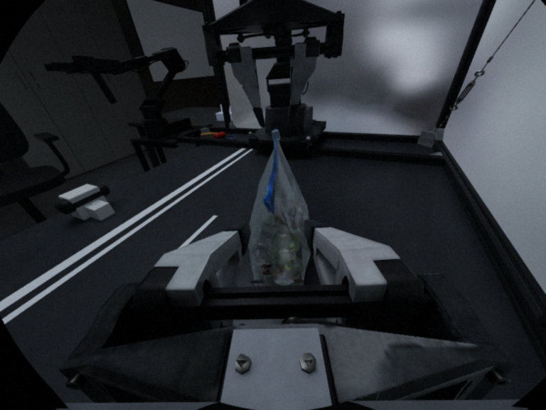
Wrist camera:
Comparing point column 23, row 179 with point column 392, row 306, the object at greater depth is point column 23, row 179.
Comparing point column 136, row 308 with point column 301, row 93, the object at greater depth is point column 301, row 93.
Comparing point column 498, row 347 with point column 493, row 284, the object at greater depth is point column 493, row 284.
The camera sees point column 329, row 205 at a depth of 39.0 cm.
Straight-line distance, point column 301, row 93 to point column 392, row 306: 25.3 cm.
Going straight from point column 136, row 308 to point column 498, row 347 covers 13.3 cm.
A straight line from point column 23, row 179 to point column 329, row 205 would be 192.4 cm long.
